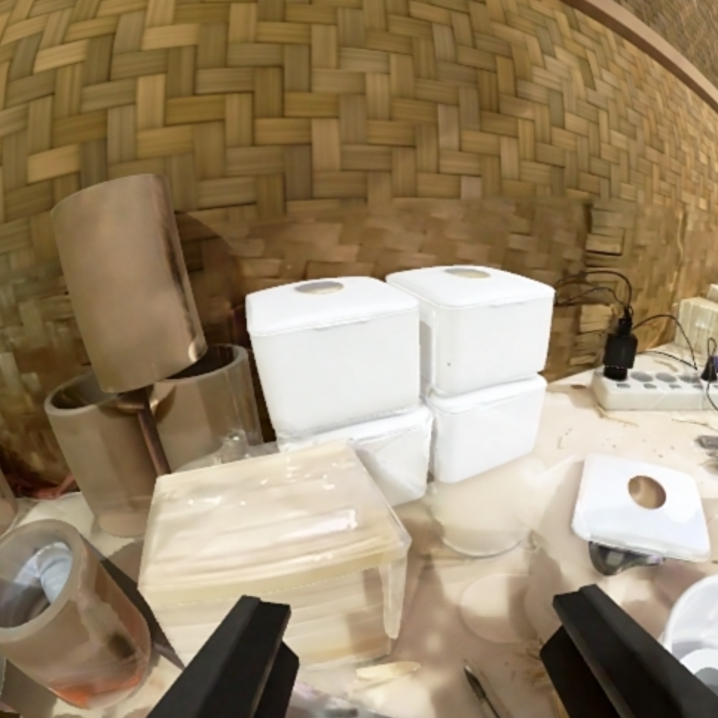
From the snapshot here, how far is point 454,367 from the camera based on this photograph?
0.293 meters

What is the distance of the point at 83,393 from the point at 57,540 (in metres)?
0.152

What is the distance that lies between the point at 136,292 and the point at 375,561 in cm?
21.1

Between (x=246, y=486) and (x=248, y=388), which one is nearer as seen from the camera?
(x=246, y=486)

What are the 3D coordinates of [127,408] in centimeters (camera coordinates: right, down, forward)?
(-17.1, 3.6, 24.3)

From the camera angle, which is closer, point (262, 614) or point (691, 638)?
point (262, 614)

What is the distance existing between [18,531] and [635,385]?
62.5cm

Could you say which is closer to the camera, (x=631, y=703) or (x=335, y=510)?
(x=631, y=703)

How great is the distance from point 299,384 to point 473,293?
14.9 cm

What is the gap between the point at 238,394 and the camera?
264 millimetres

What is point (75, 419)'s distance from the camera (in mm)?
216

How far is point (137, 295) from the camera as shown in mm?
217

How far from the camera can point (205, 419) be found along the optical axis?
0.247 m

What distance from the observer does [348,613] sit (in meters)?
0.156

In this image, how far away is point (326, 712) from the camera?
0.138 metres

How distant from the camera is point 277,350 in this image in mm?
235

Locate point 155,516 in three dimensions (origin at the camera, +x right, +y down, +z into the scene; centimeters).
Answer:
(-10.6, 8.0, 16.5)
